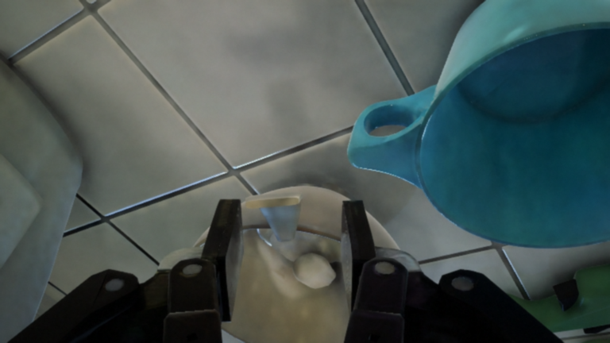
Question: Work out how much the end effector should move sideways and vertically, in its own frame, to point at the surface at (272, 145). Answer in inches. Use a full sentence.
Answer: To center the surface at (272, 145) on the tool axis, the gripper moves 0.5 in left and 0.5 in down.

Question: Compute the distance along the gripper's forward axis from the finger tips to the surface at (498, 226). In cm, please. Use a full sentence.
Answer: The surface at (498, 226) lies ahead of the gripper tips, along the gripper axis, by 2.6 cm.

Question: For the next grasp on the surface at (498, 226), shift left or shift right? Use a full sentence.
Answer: With the gripper as reference, the surface at (498, 226) sits to the right.

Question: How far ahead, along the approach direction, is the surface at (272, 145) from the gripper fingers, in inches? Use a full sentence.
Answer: The forward distance from the fingertips along the gripper's pointing direction to the surface at (272, 145) is 4.1 in.

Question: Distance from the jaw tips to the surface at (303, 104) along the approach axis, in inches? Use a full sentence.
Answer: Projected onto the approach axis, the distance from the fingertips to the surface at (303, 104) comes to 3.7 in.

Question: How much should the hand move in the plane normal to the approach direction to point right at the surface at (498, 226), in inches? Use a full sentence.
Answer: Aligning the claw with the surface at (498, 226) in the gripper's own frame takes 3.2 in right and 0.7 in down.

